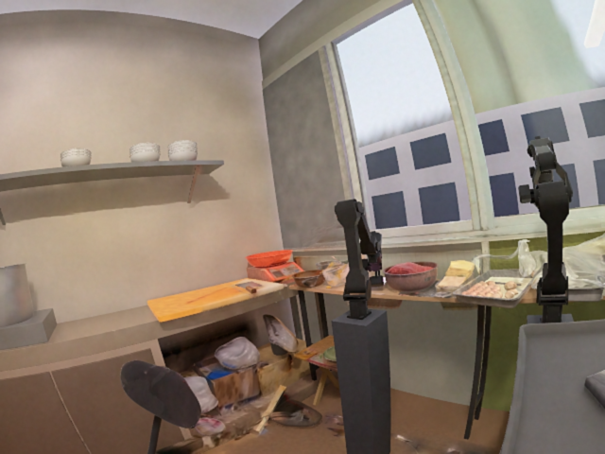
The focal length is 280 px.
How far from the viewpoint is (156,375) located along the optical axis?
51.7 cm

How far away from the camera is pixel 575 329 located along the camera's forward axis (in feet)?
1.14

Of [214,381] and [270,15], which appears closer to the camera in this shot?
[214,381]

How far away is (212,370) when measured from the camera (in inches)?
53.82

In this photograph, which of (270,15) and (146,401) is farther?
(270,15)

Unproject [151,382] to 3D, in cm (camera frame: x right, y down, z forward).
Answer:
(-34.8, 35.9, 51.1)

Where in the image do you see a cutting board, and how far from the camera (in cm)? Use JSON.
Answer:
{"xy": [176, 310], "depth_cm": 111.0}

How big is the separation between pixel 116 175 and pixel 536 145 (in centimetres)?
169.9

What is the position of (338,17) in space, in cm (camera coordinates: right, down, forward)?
(22.5, -129.6, 138.5)

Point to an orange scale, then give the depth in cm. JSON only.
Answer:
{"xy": [276, 264], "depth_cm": 162.5}

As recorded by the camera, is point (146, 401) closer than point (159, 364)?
Yes

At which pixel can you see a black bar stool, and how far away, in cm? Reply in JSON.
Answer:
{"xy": [146, 392], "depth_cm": 51.0}

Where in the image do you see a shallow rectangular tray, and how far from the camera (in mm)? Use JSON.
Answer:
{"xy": [491, 300], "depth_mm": 707}

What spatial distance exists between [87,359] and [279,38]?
7.635ft

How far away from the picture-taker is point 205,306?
45.63 inches

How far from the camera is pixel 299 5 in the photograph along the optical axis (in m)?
1.60

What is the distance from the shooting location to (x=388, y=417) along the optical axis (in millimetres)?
915

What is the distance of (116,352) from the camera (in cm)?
91.2

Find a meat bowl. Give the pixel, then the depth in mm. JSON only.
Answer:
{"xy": [413, 279], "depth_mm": 1030}

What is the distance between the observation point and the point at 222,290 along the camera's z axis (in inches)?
56.89

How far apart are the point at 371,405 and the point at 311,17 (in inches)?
86.05

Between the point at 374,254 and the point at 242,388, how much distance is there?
3.352 feet
